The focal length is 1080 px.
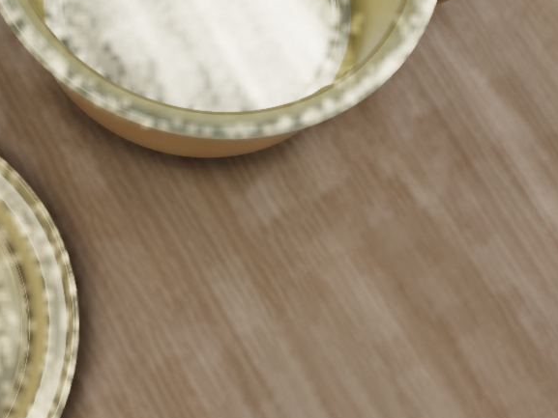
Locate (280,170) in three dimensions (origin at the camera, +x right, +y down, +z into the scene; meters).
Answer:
(0.001, -0.015, 0.415)

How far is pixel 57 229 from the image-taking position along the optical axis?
384 millimetres

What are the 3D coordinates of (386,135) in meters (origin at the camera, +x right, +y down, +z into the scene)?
(0.043, -0.029, 0.426)

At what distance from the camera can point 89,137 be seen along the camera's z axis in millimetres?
407

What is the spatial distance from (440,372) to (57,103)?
0.176 m

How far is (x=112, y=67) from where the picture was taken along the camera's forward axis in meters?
0.415

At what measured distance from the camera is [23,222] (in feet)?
1.263

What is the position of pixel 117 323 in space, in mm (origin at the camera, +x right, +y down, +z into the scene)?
(-58, 41, 388)

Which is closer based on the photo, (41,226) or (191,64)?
(41,226)

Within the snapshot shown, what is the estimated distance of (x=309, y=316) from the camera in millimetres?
400

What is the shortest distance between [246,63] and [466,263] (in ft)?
0.382

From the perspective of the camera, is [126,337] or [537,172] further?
[537,172]

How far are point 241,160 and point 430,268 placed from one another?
84mm

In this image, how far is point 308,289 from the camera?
1.321ft

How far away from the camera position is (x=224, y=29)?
427 millimetres

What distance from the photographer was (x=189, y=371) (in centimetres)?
38.7

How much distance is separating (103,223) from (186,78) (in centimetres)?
6.6

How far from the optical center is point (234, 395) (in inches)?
15.24

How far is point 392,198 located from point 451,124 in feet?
0.136

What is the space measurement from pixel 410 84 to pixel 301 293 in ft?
0.325
